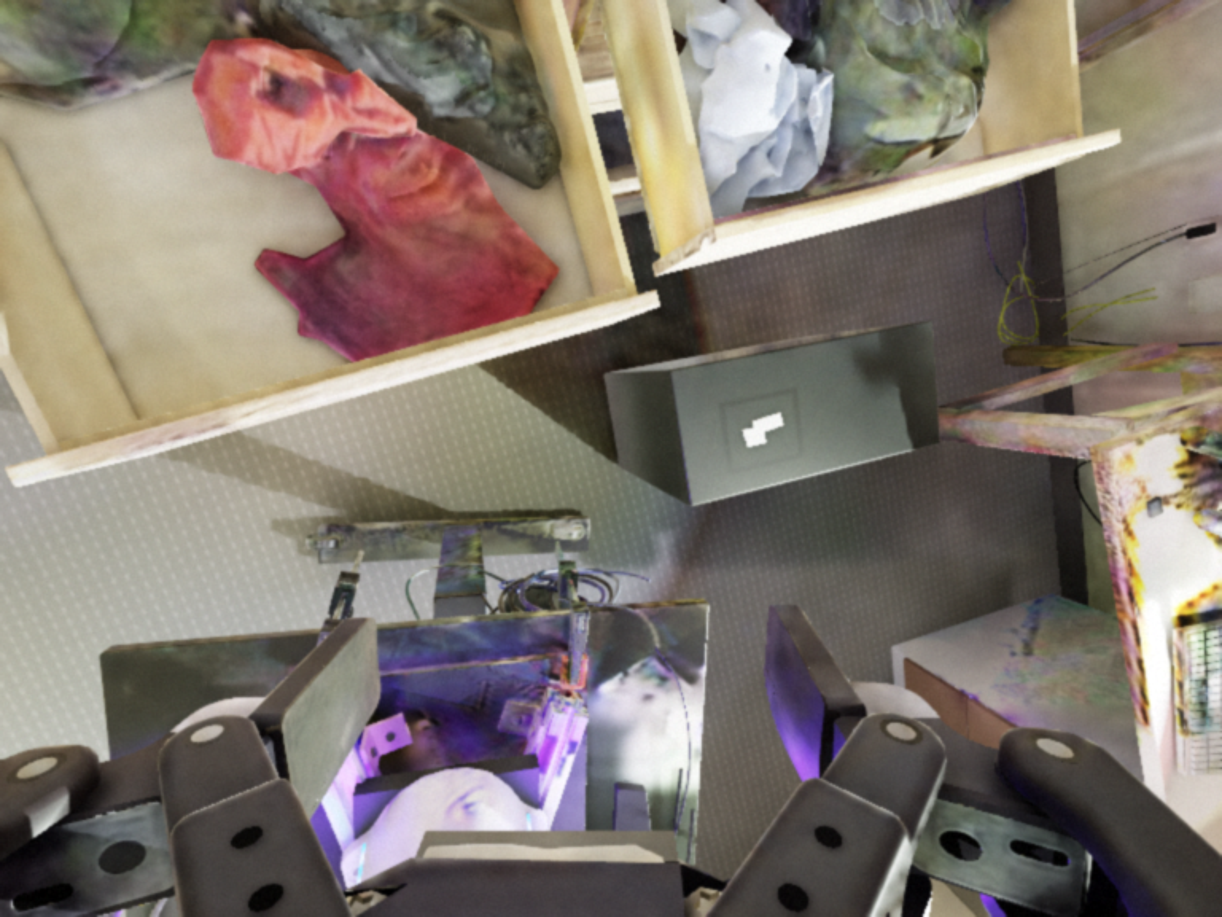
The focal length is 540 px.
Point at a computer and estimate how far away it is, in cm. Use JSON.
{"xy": [705, 421], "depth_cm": 91.8}
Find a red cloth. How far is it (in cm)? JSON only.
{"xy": [385, 279], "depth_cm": 62.5}
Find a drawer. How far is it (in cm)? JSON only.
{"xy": [1006, 128], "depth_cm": 82.5}
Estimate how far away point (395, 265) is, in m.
0.62
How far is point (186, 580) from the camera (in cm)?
115.4
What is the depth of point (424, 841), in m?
0.07
